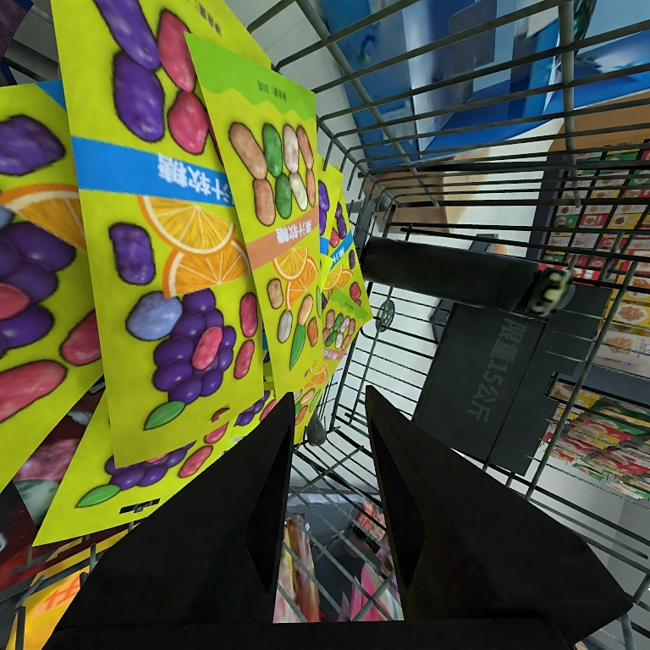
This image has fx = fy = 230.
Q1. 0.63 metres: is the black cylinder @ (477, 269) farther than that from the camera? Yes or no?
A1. No

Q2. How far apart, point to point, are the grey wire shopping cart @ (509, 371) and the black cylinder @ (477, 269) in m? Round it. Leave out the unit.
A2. 0.15

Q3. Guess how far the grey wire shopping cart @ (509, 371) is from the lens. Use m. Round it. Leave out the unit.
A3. 0.30

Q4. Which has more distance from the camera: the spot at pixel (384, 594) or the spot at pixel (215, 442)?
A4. spot at pixel (384, 594)

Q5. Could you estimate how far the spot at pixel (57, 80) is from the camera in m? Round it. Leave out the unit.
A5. 0.09

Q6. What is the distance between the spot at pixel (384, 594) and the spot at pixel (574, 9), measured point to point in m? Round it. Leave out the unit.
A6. 1.69

